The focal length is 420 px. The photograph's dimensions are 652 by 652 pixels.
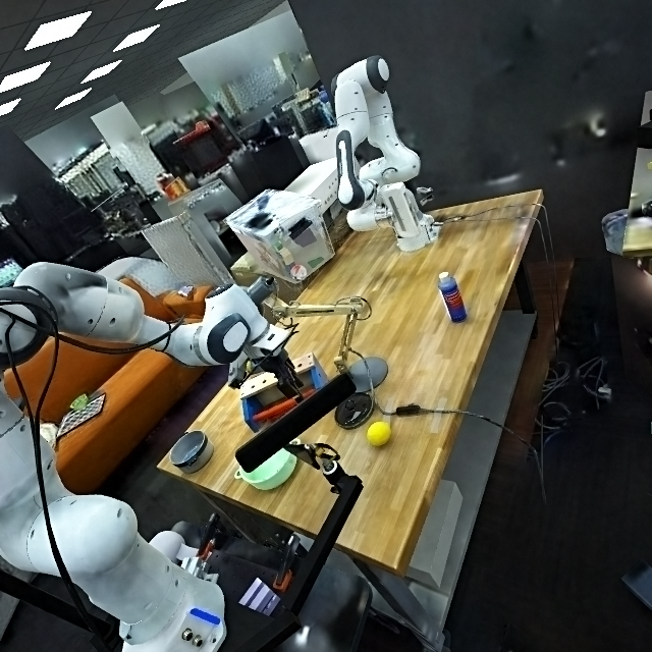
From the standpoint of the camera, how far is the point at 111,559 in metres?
0.585

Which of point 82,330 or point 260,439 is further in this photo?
point 82,330

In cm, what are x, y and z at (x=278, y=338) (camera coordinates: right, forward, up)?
(-10.6, 93.7, -2.9)

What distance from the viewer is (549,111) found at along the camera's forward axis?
2005 millimetres

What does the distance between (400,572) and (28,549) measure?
62.5 cm

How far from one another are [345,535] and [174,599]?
0.347 m

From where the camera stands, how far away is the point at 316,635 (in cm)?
76.1

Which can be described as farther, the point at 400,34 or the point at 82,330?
the point at 400,34

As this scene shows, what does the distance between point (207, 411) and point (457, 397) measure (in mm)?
894

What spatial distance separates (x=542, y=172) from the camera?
7.234 ft

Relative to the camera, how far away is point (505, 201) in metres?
1.737

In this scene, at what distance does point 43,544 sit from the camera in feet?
1.920

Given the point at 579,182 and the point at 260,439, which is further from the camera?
the point at 579,182

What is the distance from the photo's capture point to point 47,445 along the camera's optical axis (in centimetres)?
62.1

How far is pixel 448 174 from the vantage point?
2463mm

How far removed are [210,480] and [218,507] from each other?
23.2 centimetres

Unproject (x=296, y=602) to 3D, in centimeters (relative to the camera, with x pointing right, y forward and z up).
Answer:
(-3.0, 42.6, -28.2)
